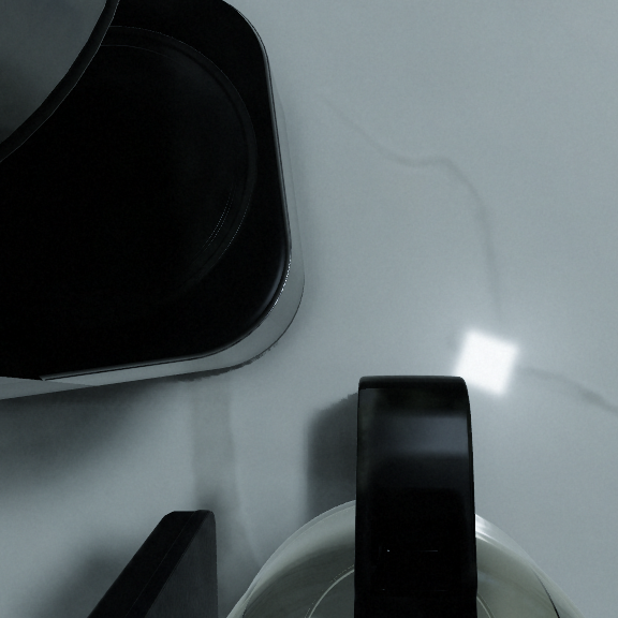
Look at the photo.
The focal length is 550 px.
How far should the fingers shift up or down, in the wrist frame, to be in line with the point at (431, 191)? (Unit: inches) Format: JSON Count up as positive. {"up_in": 2.7}
As viewed from the wrist camera, by how much is the point at (152, 359) above or below the gripper's line? (Unit: inches) Format: JSON Use signs: + is up. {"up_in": 0.3}
from the fingertips, is the point at (400, 512) under 0.7 inches away
Format: JSON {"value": false}
The gripper must shift which way to line up with the point at (152, 359), left or right? Format: JSON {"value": "left"}
In the direction the fingers point, how far is the point at (152, 359) ahead of the jaws? (Unit: inches) Format: JSON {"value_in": 4.0}
